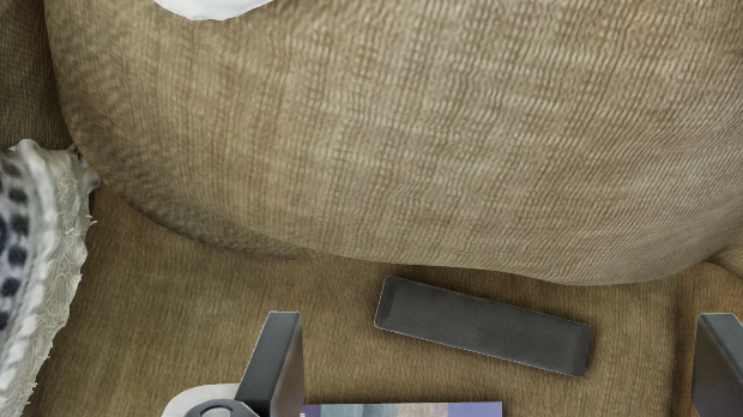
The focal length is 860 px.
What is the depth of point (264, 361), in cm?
16.3
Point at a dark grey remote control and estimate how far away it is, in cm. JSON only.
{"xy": [403, 308], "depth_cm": 70.7}
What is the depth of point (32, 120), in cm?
62.3
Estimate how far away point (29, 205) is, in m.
0.60
